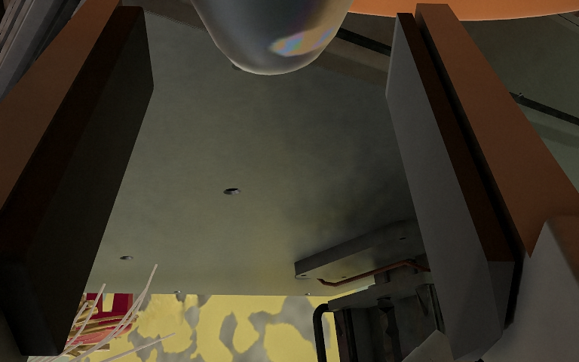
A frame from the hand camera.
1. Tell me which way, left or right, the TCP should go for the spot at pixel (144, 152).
Left
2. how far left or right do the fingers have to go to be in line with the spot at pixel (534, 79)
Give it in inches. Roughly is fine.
Right 7 in
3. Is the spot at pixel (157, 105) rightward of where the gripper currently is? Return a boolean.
False
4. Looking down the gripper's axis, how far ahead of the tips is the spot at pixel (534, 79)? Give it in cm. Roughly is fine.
29 cm
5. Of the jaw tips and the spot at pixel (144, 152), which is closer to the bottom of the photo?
The spot at pixel (144, 152)
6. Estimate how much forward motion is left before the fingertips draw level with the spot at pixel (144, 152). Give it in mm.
203 mm
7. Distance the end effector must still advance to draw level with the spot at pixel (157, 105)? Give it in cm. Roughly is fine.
18 cm
